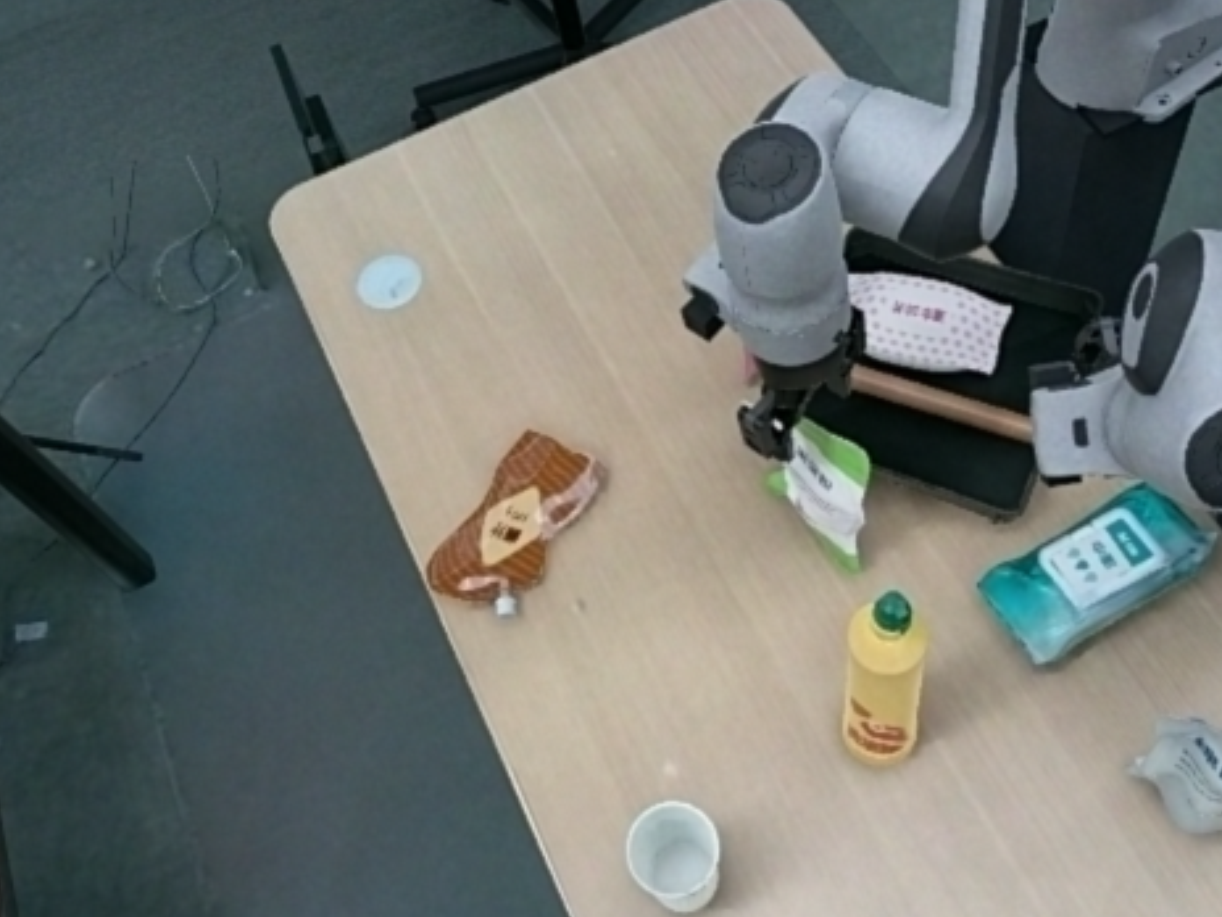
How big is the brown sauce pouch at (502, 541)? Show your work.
Physical span ~ 18.4 cm
Opposite edges: (461, 598), (571, 448)
Apparent span = sqrt((571 - 461)**2 + (598 - 448)**2) = 186 px
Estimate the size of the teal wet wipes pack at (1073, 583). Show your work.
Physical span ~ 20.4 cm
Opposite edges: (1006, 625), (1186, 513)
Apparent span = sqrt((1186 - 1006)**2 + (625 - 513)**2) = 212 px
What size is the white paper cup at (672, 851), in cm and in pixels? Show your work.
Physical span ~ 8.7 cm
Opposite edges: (672, 801), (672, 908)
Apparent span = 908 - 801 = 107 px
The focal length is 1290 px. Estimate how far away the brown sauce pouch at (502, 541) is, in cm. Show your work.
Depth = focal length * physical span / apparent span = 1290 * 18.4 / 186 = 127.6 cm
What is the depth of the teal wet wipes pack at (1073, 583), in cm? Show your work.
Depth = focal length * physical span / apparent span = 1290 * 20.4 / 212 = 124.1 cm
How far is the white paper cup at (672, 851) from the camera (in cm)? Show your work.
Depth = focal length * physical span / apparent span = 1290 * 8.7 / 107 = 104.9 cm
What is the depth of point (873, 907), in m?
1.082
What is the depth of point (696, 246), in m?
1.456
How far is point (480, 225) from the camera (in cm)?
150.4
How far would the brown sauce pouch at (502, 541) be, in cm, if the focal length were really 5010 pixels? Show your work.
Depth = focal length * physical span / apparent span = 5010 * 18.4 / 186 = 495.6 cm
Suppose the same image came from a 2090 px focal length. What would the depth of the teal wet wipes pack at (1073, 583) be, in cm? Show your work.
Depth = focal length * physical span / apparent span = 2090 * 20.4 / 212 = 201.1 cm
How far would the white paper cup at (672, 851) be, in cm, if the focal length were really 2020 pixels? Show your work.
Depth = focal length * physical span / apparent span = 2020 * 8.7 / 107 = 164.2 cm
